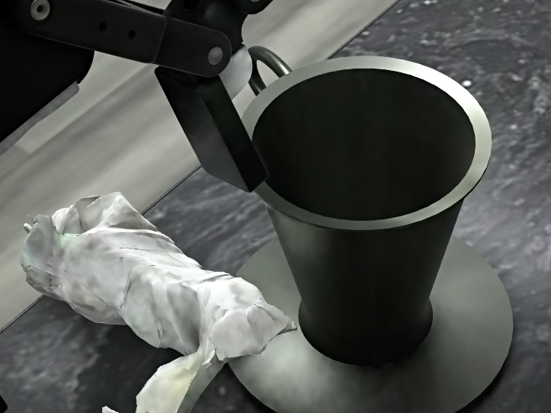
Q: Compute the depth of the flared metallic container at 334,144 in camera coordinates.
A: 54.0 centimetres
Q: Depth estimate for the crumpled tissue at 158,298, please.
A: 52.0 centimetres
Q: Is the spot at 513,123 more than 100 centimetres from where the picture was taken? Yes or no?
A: no
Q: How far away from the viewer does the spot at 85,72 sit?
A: 42.7 centimetres
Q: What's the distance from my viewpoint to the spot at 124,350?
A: 55.7 centimetres
